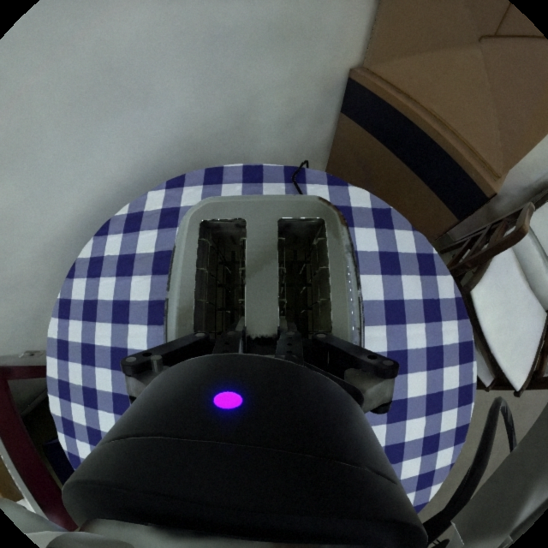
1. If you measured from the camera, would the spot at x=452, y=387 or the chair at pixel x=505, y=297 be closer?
the spot at x=452, y=387
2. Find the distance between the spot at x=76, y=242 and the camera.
19.5 in
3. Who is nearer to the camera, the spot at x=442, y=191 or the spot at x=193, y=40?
the spot at x=193, y=40
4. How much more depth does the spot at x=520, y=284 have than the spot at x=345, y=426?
22.8 in
